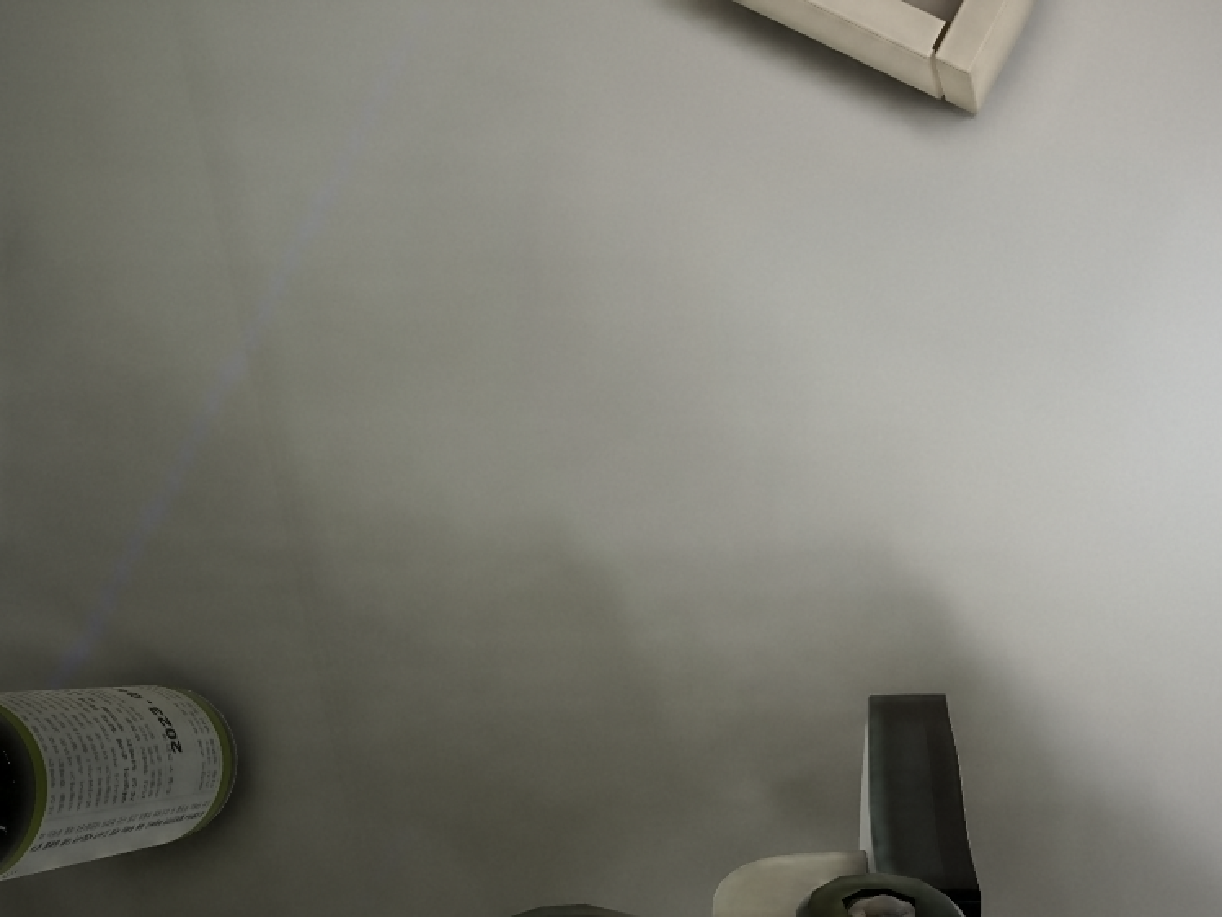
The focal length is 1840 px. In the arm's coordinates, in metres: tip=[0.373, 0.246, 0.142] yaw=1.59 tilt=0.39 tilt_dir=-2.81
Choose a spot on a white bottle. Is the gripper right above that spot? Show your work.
White bottle: pixel (159, 743)
Going straight down, the gripper lands at: (1101, 739)
Offset right in the image: about -0.132 m
Offset up in the image: about -0.003 m
Image right, in the arm's axes = (cos(yaw), sin(yaw)) = (cos(1.59), sin(1.59)) = (-0.019, 1.000)
Image up, in the arm's axes = (-sin(yaw), cos(yaw)) = (-1.000, -0.019)
Move = offset right * image right + offset up * image up = -0.132 * (-0.019, 1.000) + (-0.003) * (-1.000, -0.019) = (0.006, -0.132) m
Target = tip + move = (0.373, 0.246) + (0.006, -0.132) = (0.379, 0.114) m
Distance to move = sqrt(0.006^2 + (-0.132)^2) = 0.132 m
Lined up (within 0.02 m)? 0.132 >= 0.02, so no
